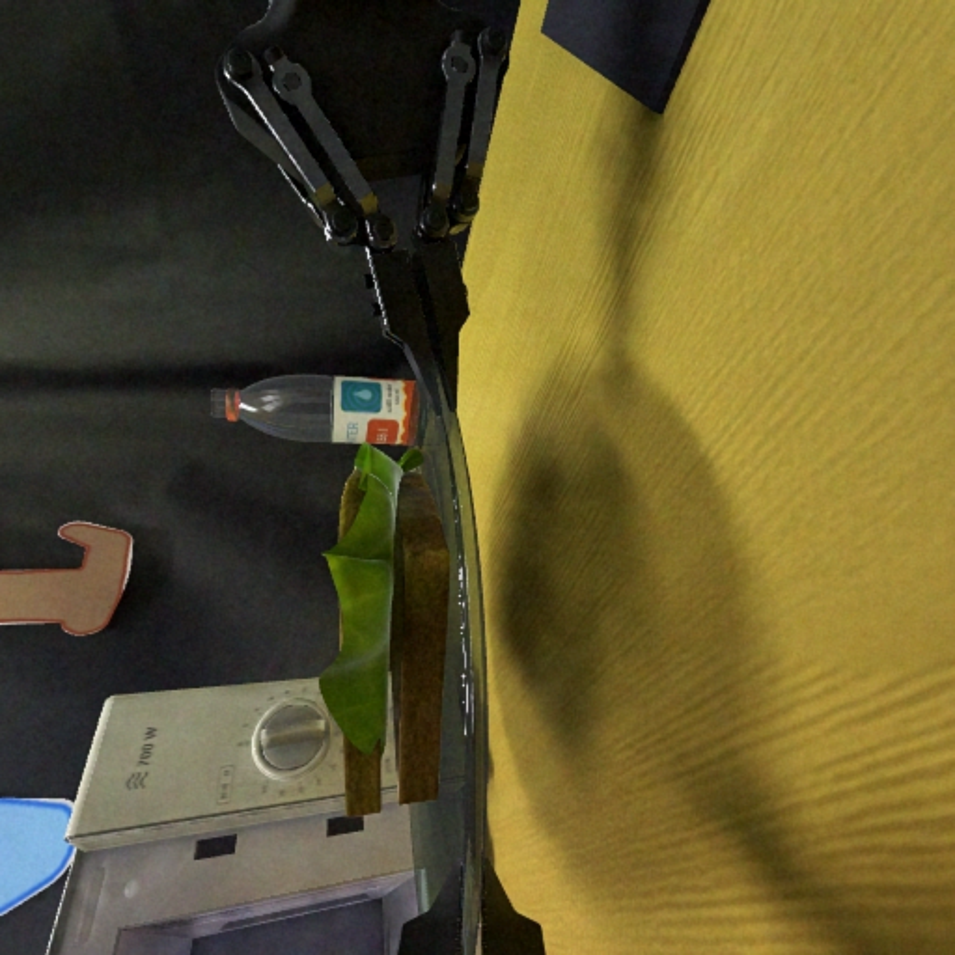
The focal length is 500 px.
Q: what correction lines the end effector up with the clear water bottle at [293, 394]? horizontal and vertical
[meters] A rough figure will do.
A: Left: 0.17 meters; up: 0.22 meters
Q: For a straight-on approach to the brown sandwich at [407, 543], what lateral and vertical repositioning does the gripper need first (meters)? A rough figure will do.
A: Left: 0.02 meters; up: 0.09 meters
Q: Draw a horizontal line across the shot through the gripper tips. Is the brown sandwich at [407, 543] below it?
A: No
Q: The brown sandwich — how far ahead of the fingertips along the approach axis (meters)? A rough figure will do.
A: 0.03 meters
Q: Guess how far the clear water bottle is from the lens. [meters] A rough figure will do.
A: 0.45 meters
